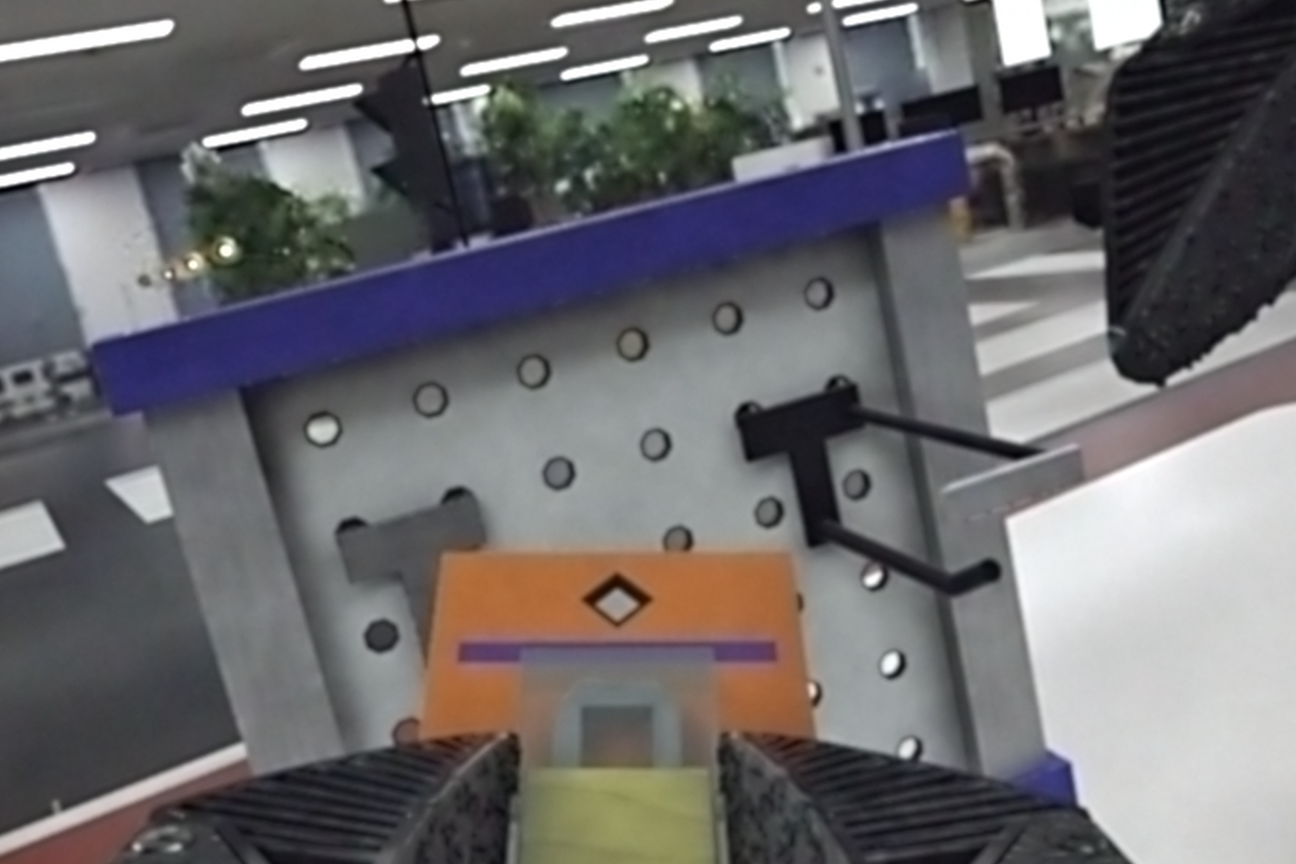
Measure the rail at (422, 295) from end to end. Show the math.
Actual size ≈ 20.5 cm
Opposite edges: (100, 379), (966, 154)
Size in pixels = √((966 - 100)² + (379 - 154)²) = 895 px
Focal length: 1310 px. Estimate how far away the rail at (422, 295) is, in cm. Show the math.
Depth = focal length · actual size / size in pixels = 1310 · 20.5 / 895 = 30.0 cm
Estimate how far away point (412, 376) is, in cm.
29.7
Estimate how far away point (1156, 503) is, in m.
0.722
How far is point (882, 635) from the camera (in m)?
0.343
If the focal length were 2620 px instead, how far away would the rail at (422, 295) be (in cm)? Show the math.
Depth = focal length · actual size / size in pixels = 2620 · 20.5 / 895 = 60.0 cm
